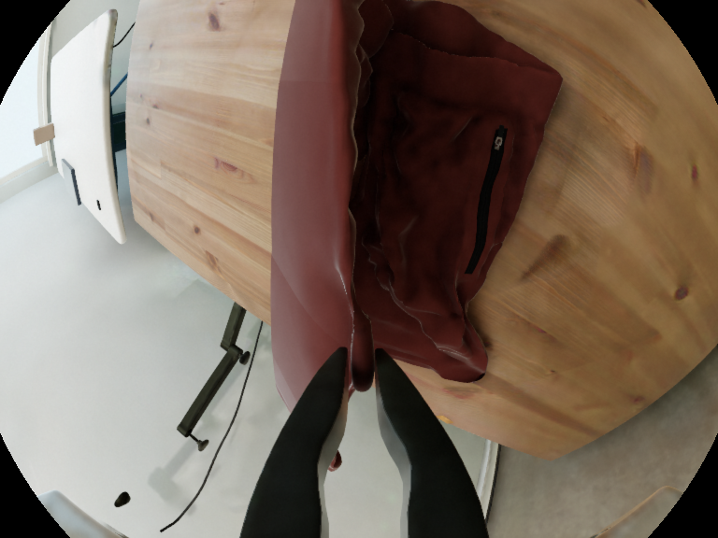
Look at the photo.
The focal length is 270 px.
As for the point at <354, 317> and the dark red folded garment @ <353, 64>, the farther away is the point at <354, 317>.
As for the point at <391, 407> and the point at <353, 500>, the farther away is the point at <353, 500>.
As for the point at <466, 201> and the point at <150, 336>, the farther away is the point at <150, 336>.
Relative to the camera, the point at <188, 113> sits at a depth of thirty-one centimetres.
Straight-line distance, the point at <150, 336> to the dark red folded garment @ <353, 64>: eighty-seven centimetres.
